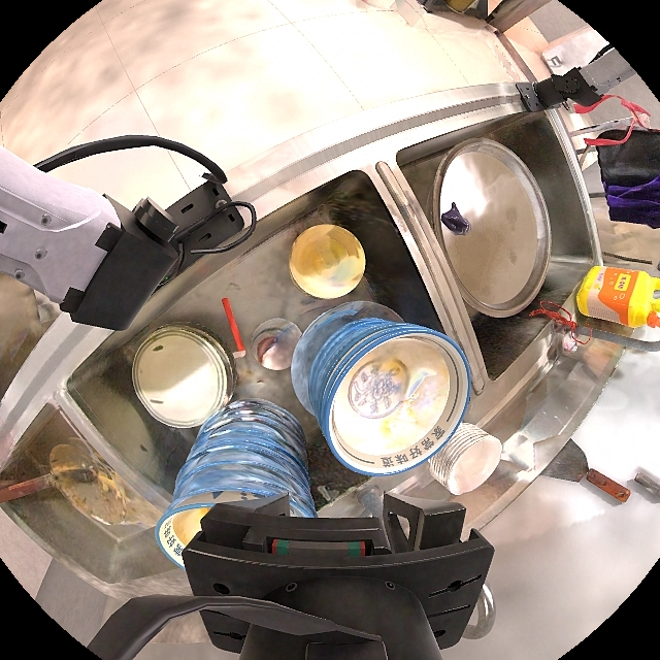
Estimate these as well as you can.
Query: Is point [569, 350] located more distant from the camera compared to the steel wash basin near [494, 264]?
Result: No.
Query: Given point [441, 375] and the small yellowish bowl near [330, 259], return the one farther from the camera.
Result: The small yellowish bowl near [330, 259].
Query: Depth of the pale round container near [195, 384] from the viewer?
Result: 444 millimetres.
Query: How far apart are the strainer ladle near [97, 496] and the small yellowish bowl near [330, 259] in real space, point to point?
Result: 800 millimetres.
Query: Need the closer of the strainer ladle near [97, 496] and point [60, 235] to the camera.
Result: Point [60, 235].
